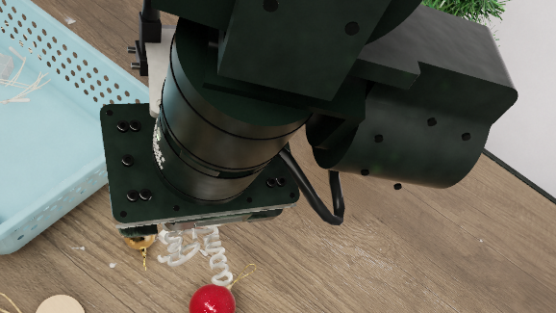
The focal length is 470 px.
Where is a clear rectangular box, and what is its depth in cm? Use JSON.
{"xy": [1, 75], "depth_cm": 51.4}
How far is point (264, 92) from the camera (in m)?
0.157
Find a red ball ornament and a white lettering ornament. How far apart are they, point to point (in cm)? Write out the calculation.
Red ball ornament: at (215, 311), depth: about 42.5 cm
White lettering ornament: at (177, 245), depth: about 32.3 cm
Offset in the image plane: about 6.9 cm
Depth offset = 42.5 - 32.3 = 10.2 cm
Distance = sqrt(offset in the image plane^2 + depth offset^2) = sqrt(6.9^2 + 10.2^2) = 12.3 cm
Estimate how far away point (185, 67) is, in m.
0.153
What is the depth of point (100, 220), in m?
0.480
